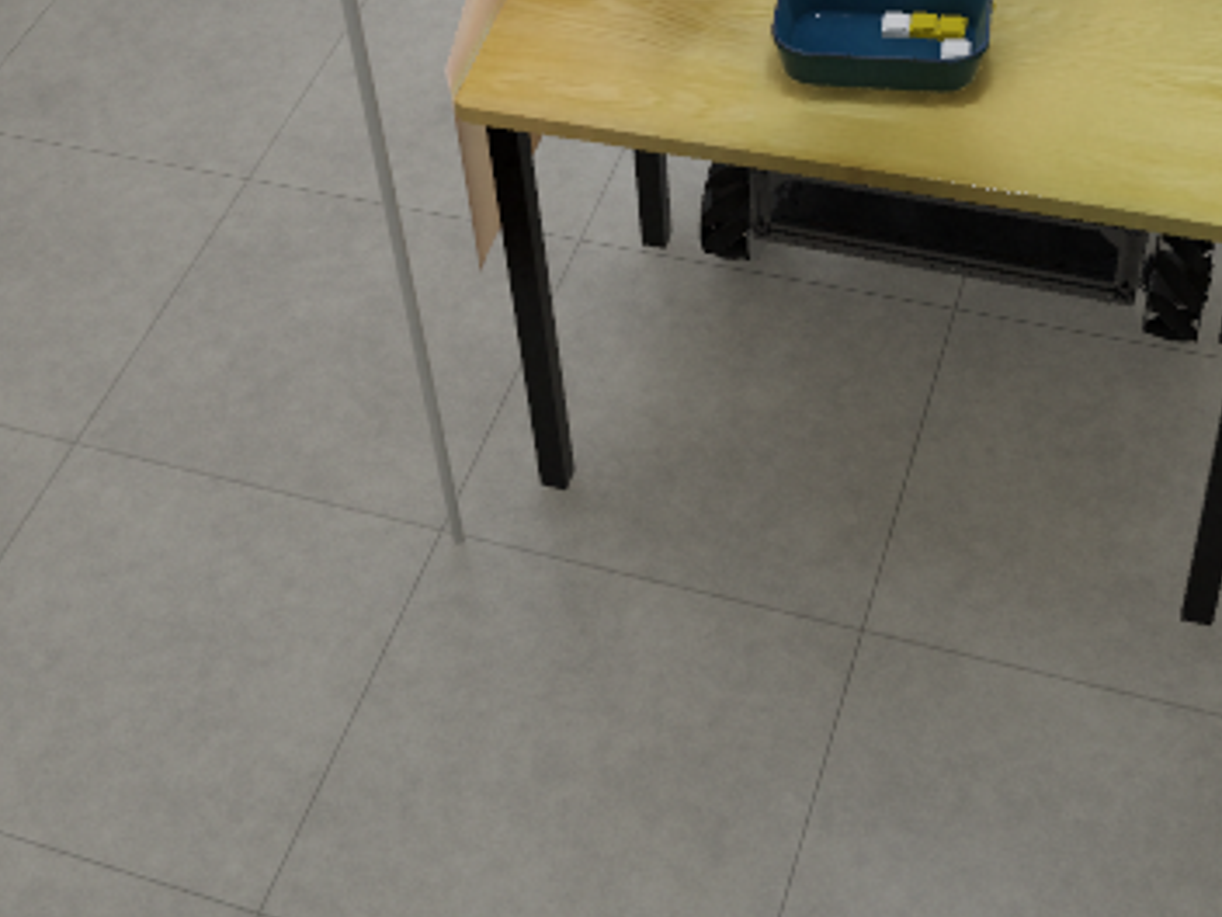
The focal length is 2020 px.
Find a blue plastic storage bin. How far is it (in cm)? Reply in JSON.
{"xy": [824, 46], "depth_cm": 236.8}
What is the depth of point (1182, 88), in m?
2.25
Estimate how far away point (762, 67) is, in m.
2.36
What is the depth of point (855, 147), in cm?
224.0
